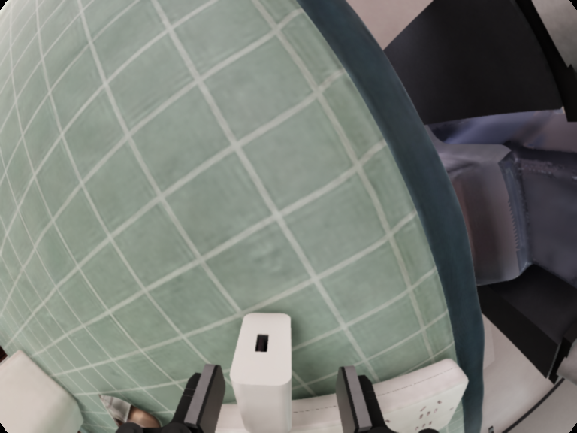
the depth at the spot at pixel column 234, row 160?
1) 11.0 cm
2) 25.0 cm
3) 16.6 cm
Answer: 1
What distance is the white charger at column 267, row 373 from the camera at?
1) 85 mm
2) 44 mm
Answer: 1
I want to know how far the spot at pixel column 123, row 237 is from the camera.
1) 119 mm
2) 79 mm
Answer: 1
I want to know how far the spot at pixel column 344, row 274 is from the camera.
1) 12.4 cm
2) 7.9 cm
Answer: 1
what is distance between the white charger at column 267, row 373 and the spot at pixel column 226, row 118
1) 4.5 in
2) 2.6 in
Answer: 1
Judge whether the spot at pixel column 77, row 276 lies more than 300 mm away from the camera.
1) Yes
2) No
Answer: 2
